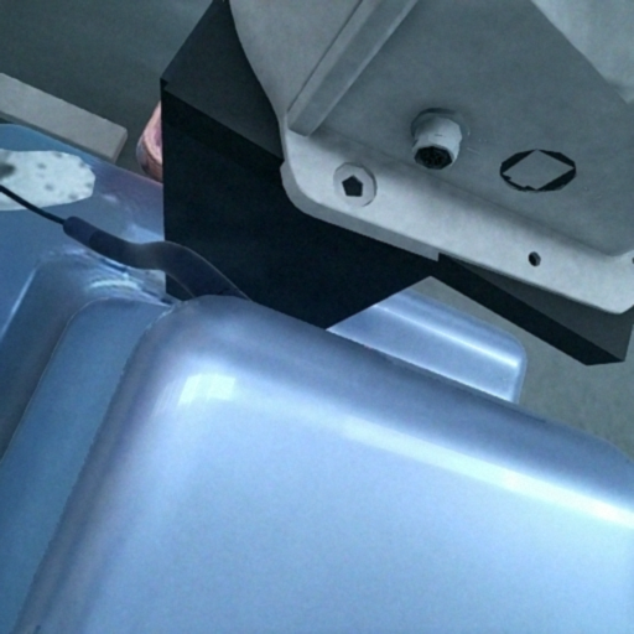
Q: what is distance of the point at [344, 409] to the camera
(in centimetres) Answer in JSON.
A: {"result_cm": 14.3}
Q: Is it the case that the point at [582, 251] is closer to the camera than the point at [147, 363]? Answer in JSON.
A: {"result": false}
Q: Which of the point at [227, 256] and the point at [572, 346] is the camera farther from? Answer in JSON.
A: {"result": "point at [227, 256]"}
Q: For this image, is the camera closer to the point at [456, 473] or not, when compared with the point at [126, 488]? Answer in JSON.
A: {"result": false}
Q: Please estimate how far the point at [126, 488] lies from the point at [456, 473]. (in centimetres) Answer in JSON.
A: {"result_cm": 9.7}
